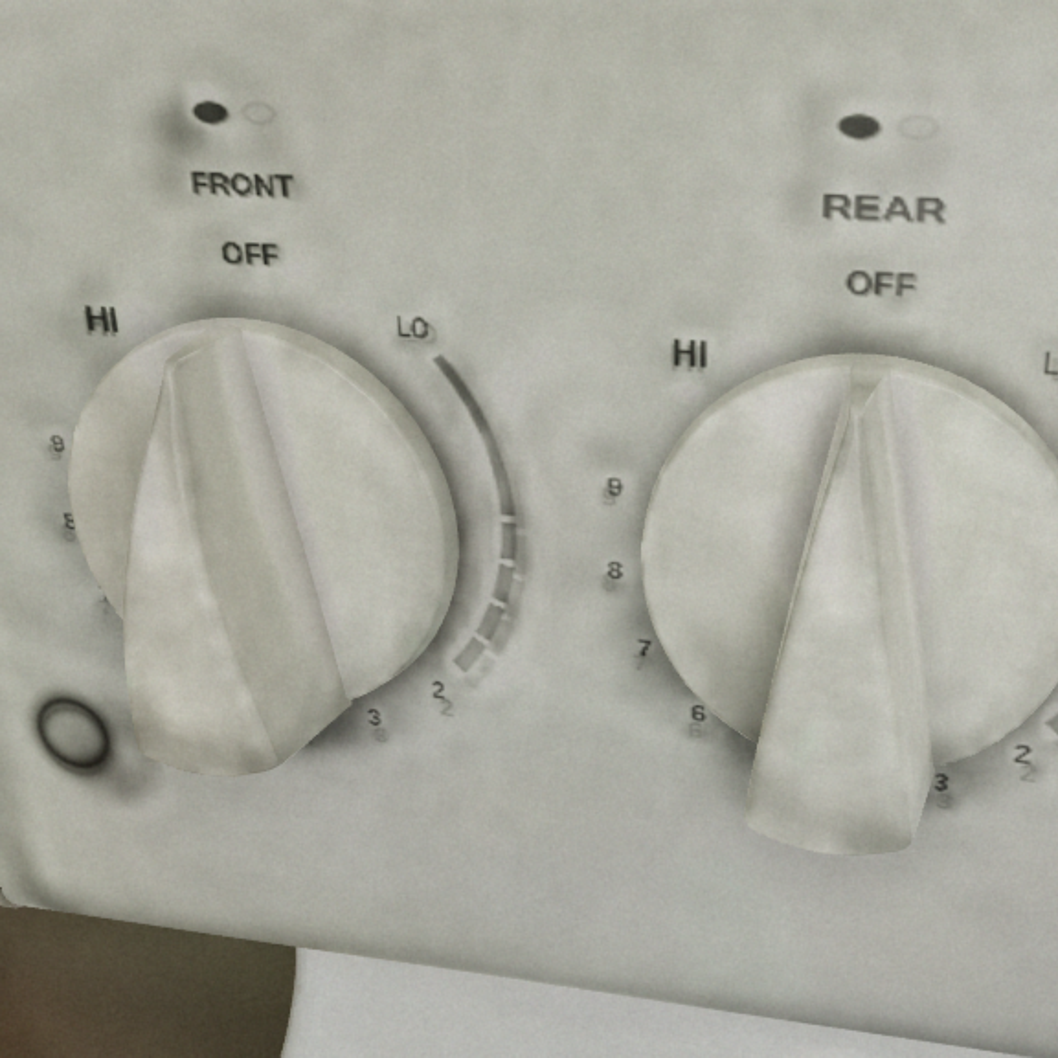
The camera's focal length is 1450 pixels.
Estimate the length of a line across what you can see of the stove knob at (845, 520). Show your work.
Actual span ≈ 4.9 cm
Edge pixels: (773, 368), (959, 760)
Span in the image = √((959 - 773)² + (760 - 368)²) = 434 px
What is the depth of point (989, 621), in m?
0.157
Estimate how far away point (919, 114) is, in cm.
14.6
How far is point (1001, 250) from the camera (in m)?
0.149
